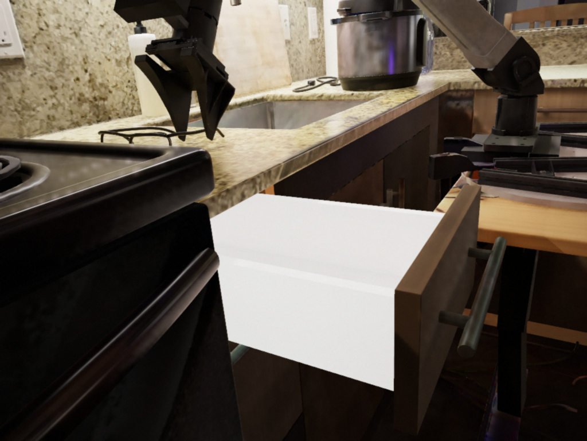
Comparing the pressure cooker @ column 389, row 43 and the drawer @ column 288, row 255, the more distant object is the pressure cooker.
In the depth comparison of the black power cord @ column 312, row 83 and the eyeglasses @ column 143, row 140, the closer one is the eyeglasses.
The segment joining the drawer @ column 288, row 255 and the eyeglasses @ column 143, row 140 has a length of 24.7 centimetres.
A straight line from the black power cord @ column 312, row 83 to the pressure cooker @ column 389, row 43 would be 39.0 centimetres long.
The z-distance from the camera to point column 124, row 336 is 24.0 centimetres.
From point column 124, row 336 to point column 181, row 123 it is 45.1 centimetres.
